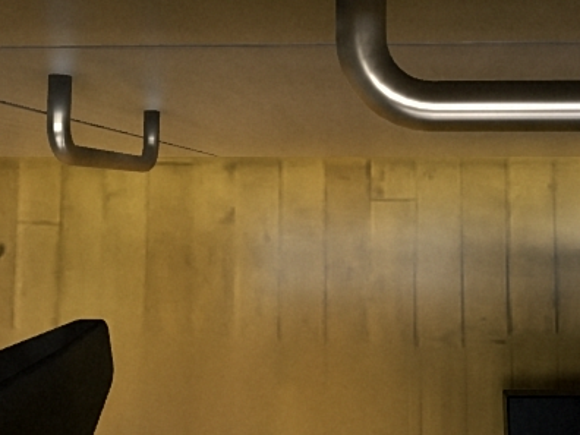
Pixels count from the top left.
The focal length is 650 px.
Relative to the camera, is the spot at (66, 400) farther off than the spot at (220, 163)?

No

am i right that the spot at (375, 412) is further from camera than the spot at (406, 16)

Yes

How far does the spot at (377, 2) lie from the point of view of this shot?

About 3.8 in

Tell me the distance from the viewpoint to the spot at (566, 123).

About 3.7 in

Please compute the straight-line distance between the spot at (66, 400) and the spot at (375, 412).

About 31.6 in

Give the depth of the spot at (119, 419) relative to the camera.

About 34.8 in

